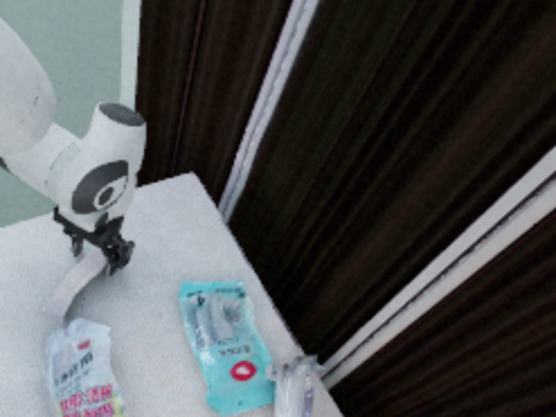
closest to cam between the white tube @ (x=82, y=269) and the spot at (x=401, y=107)?
A) the spot at (x=401, y=107)
B) the white tube @ (x=82, y=269)
Answer: A) the spot at (x=401, y=107)
closest to cam between the spot at (x=523, y=107) and the spot at (x=156, y=21)?
A) the spot at (x=523, y=107)
B) the spot at (x=156, y=21)
Answer: A) the spot at (x=523, y=107)
closest to cam between the spot at (x=320, y=154) and the spot at (x=34, y=393)?
A) the spot at (x=34, y=393)
B) the spot at (x=320, y=154)
Answer: A) the spot at (x=34, y=393)
Find the distance between the spot at (x=343, y=93) and the camera.
A) 228.8 cm
B) 88.5 cm
C) 142.3 cm
D) 55.0 cm
Answer: B) 88.5 cm
Distance of the spot at (x=332, y=147) from the lens?
A) 403.7 cm
B) 193.7 cm
C) 93.0 cm
D) 44.6 cm
Answer: C) 93.0 cm
